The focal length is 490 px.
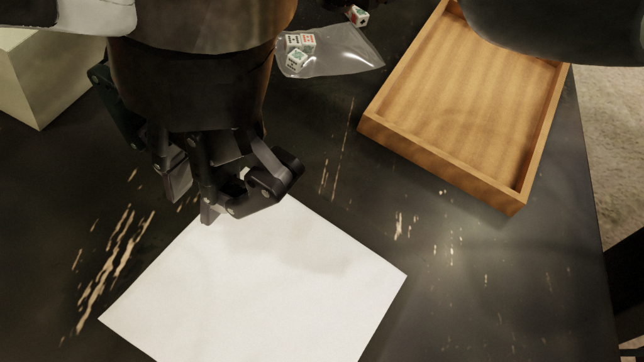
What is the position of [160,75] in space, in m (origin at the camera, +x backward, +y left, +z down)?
(-0.191, 0.063, -0.041)

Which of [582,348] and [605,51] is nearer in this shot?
[605,51]

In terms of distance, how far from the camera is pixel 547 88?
1.864 ft

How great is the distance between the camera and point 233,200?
287mm

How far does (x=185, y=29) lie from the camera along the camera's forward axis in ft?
0.537

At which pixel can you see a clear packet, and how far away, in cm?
(333,46), 51.4 cm

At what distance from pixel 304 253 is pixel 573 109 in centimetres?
38.7

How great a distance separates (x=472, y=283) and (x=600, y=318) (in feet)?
0.387

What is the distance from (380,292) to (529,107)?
295mm

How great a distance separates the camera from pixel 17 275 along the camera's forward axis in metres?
0.338

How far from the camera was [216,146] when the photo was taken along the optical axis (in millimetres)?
253

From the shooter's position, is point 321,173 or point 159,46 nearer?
point 159,46

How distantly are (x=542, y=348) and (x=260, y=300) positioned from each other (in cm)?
23.2

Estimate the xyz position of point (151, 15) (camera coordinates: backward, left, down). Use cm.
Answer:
(-15.9, 5.6, -5.4)

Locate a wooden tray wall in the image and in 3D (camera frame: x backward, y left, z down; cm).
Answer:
[401, 143], at (-46.2, -7.6, -3.6)

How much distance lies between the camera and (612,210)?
1033 millimetres

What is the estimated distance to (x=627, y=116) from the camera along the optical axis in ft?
4.000

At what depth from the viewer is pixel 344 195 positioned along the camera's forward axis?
1.425 ft

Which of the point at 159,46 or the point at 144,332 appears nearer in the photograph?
the point at 159,46
